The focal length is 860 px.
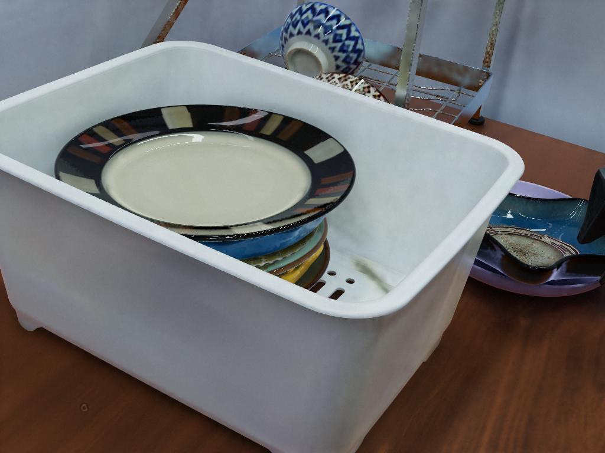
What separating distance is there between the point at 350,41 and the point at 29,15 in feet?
1.320

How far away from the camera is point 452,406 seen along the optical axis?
0.654m

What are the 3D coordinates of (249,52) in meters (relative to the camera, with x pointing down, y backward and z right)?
(-0.214, -1.054, -0.066)

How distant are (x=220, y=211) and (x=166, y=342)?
10.6 centimetres

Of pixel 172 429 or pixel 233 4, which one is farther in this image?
pixel 233 4

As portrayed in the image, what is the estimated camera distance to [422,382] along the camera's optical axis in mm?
673

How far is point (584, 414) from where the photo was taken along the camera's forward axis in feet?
2.174

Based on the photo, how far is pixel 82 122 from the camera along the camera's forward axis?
0.698 m

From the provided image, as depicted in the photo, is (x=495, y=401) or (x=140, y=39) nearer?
(x=495, y=401)

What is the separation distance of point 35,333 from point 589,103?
2.581ft

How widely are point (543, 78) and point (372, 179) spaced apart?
519 mm

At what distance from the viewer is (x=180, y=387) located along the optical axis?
1.935 ft

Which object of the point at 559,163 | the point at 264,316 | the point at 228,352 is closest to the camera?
the point at 264,316

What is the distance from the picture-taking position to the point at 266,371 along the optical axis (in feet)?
1.732

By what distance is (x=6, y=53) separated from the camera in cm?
73.4

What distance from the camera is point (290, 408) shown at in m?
0.534

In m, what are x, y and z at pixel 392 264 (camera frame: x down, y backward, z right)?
(0.033, -0.743, 0.078)
